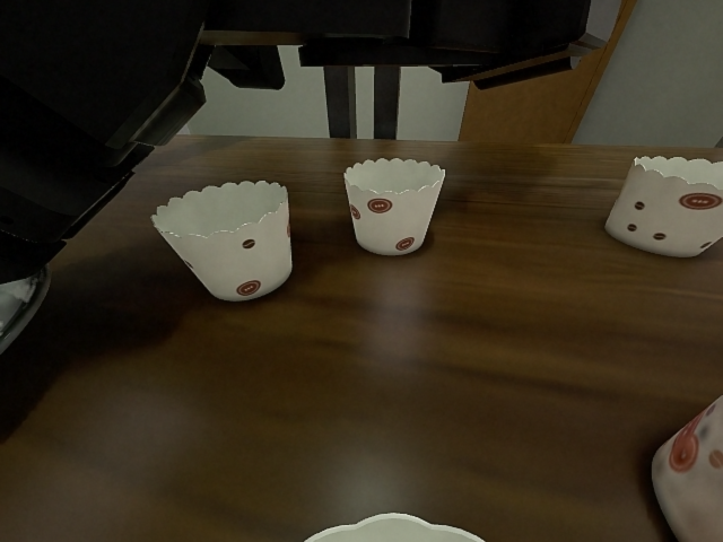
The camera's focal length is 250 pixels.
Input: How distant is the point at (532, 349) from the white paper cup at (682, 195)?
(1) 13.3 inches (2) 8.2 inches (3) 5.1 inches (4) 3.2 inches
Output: 3
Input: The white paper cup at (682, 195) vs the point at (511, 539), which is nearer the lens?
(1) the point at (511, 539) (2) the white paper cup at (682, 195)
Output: 1
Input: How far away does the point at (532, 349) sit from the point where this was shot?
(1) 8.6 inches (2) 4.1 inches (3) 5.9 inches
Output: 2
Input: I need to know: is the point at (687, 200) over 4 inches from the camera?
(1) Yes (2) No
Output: 1
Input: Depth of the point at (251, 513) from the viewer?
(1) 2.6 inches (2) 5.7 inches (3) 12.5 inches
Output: 1
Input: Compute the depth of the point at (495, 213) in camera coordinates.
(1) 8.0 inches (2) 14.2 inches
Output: 1
